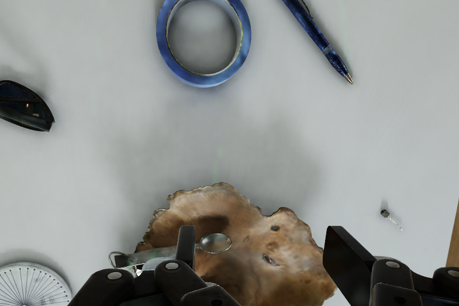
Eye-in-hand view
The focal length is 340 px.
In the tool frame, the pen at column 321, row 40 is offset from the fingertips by 10.3 cm to the right, 11.7 cm up and 23.8 cm forward.
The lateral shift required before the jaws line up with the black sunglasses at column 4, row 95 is 22.2 cm to the left.
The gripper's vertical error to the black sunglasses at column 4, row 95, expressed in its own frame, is 6.3 cm up.
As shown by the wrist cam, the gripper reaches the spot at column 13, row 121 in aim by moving up.
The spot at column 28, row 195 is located 30.3 cm from the end effector's fingertips.
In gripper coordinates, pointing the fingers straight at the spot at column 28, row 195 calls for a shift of 21.3 cm to the left and 4.1 cm down.
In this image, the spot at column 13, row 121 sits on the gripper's left.
